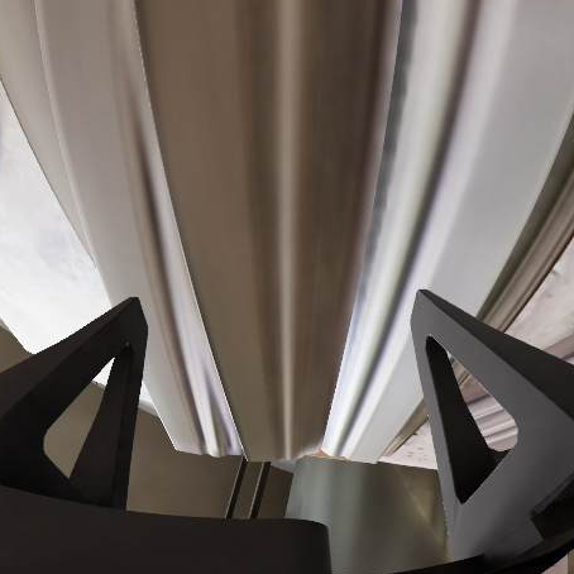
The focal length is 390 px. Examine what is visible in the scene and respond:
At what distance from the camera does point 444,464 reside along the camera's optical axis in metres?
0.094

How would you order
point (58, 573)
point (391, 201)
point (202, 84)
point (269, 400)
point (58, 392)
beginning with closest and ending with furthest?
1. point (58, 573)
2. point (58, 392)
3. point (202, 84)
4. point (391, 201)
5. point (269, 400)

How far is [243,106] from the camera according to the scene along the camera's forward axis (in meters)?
0.106

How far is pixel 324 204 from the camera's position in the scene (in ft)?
0.453

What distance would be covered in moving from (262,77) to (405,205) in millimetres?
72

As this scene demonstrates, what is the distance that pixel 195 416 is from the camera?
31.6 centimetres

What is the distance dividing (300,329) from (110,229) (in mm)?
100

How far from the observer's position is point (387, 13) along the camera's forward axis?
90 mm

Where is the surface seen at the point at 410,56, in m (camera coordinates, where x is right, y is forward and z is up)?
(0.038, 0.103, 0.071)

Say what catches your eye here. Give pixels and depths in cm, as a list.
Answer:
- wide dark brown moulding (243, 130): 11.2 cm

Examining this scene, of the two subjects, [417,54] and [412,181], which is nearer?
[417,54]

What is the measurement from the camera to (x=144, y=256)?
0.166 metres

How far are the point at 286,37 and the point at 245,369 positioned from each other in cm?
17.4

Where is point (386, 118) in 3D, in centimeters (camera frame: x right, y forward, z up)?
(3.2, 11.7, 5.5)

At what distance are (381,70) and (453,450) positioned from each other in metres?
0.110

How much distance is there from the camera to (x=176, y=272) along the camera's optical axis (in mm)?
174

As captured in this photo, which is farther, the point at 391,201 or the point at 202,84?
the point at 391,201

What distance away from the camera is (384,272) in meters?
0.171
